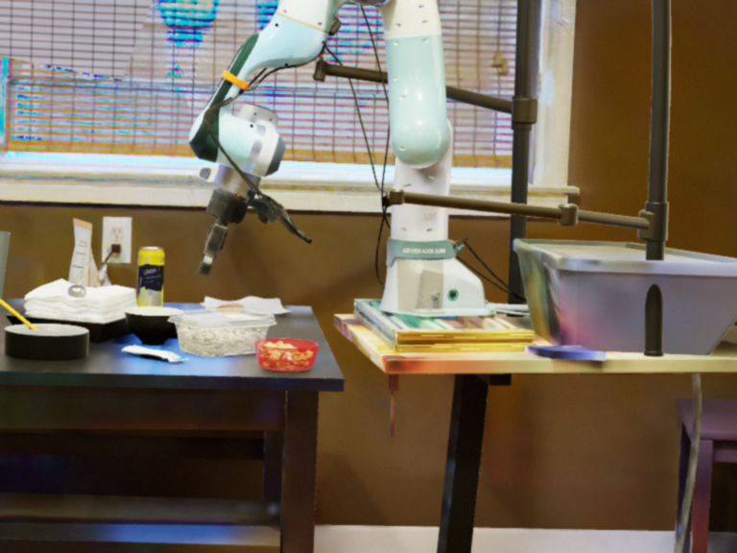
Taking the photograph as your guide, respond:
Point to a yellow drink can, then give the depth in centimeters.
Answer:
(151, 254), 453.7 centimeters

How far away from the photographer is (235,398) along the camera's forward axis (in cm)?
388.0

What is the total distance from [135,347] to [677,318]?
39.69 inches

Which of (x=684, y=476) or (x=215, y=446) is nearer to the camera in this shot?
(x=215, y=446)

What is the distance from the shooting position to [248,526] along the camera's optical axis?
3947 millimetres

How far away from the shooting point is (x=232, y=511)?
406.3 centimetres

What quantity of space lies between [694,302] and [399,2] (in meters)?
0.791

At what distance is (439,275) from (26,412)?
827mm

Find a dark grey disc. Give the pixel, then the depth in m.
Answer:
(47, 335), 3.931 m

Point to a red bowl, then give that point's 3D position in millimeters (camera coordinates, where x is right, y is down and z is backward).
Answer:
[289,355], at (-144, 144, -3906)

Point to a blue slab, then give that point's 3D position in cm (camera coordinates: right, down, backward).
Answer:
(587, 352), at (39.4, 13.7, -386.4)

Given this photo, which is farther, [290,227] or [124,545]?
[290,227]

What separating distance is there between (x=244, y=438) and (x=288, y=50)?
1.206 meters

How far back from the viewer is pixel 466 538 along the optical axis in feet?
13.720

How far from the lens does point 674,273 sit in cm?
388.9

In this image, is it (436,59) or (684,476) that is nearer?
(436,59)

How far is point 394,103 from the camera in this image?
4071mm

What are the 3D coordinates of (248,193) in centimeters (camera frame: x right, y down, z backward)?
(-23.6, -16.3, -421.5)

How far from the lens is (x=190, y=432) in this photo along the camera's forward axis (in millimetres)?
4907

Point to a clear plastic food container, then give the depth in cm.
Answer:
[207, 330], 403.4 cm

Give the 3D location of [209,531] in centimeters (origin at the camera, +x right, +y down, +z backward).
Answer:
(-28.8, 46.2, -389.8)

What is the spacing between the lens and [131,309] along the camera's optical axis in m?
4.208
